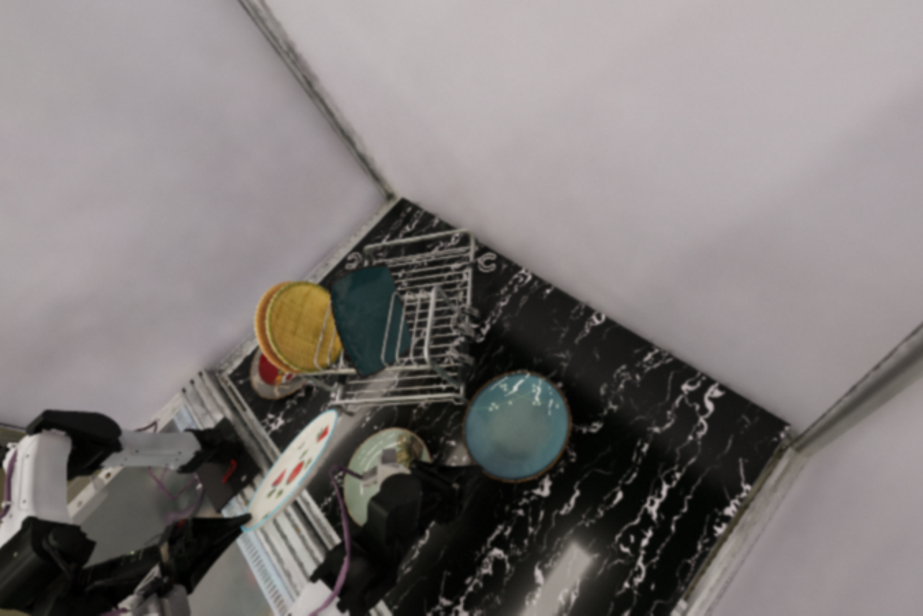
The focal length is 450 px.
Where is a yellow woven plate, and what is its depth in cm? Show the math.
Location: (305, 317)
Endpoints: (291, 367), (301, 281)
Span in pixels = √((301 − 291)² + (367 − 281)²) = 87 px
Physical span ≈ 16.8 cm
Distance = focal length × physical span / span in pixels = 450 × 16.8 / 87 = 86.9 cm
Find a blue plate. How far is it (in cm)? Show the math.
Location: (504, 432)
Endpoints: (516, 371), (516, 481)
Span in pixels = 481 − 371 = 110 px
Physical span ≈ 21.1 cm
Distance = focal length × physical span / span in pixels = 450 × 21.1 / 110 = 86.3 cm
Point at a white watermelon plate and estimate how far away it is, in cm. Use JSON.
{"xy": [284, 473], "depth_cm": 75.9}
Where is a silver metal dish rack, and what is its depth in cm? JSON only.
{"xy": [466, 332], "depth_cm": 97.9}
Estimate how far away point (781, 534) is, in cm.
59.1
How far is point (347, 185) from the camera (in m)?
1.338
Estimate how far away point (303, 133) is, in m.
1.175
